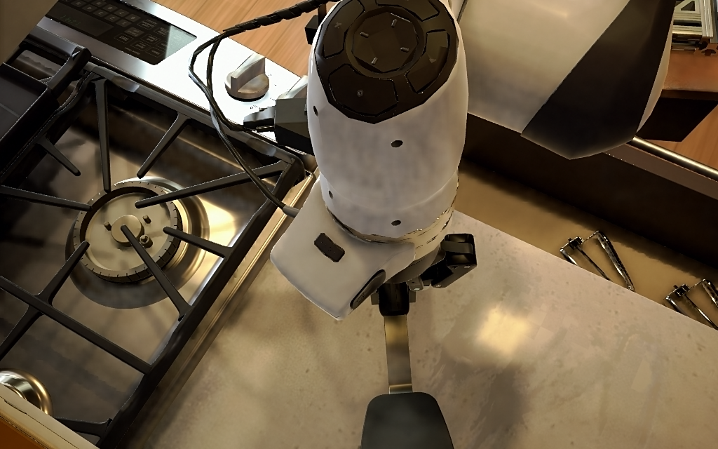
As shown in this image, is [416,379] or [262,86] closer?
[416,379]

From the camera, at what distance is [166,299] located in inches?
30.23

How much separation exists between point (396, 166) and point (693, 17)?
0.800 meters

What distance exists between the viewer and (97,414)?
71.8 centimetres

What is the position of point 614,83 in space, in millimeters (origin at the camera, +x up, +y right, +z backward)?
(73, 132, -369)

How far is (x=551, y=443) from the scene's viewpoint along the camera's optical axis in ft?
2.130

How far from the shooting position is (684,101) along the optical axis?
1.045m

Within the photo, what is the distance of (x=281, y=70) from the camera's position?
866mm

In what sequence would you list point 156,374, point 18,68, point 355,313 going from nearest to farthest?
point 156,374 → point 355,313 → point 18,68

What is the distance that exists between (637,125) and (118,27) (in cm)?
71.0

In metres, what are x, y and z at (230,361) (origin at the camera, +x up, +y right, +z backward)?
(-0.135, -0.126, -0.703)

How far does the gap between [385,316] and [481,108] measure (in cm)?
28.2

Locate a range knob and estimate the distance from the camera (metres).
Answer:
(245, 80), 0.808 metres

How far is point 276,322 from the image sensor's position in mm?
718

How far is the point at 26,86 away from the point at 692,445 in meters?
0.763

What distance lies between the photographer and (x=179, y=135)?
81.7 cm

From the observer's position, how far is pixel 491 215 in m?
0.961

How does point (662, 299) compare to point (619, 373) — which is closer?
point (619, 373)

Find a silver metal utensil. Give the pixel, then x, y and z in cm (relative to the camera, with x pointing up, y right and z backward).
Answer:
(668, 302), at (-9.5, 37.9, -87.5)
